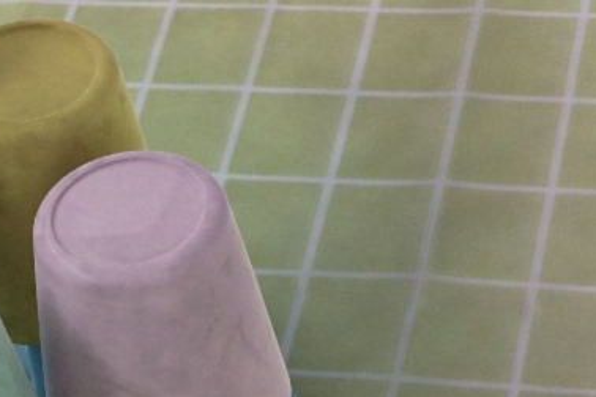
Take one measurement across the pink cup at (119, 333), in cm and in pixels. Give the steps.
Physical size ≈ 6.7 cm
Edge pixels: (42, 359), (258, 287)
Size in the image = √((258 − 42)² + (359 − 287)²) = 228 px
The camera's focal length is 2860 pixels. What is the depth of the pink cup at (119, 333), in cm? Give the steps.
Distance from the camera = focal length × physical size / size in the image = 2860 × 6.7 / 228 = 84.0 cm
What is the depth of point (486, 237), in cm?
98.6
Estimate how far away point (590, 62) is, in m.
1.039
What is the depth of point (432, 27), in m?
1.067
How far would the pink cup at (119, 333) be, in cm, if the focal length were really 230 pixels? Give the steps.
Distance from the camera = focal length × physical size / size in the image = 230 × 6.7 / 228 = 6.8 cm
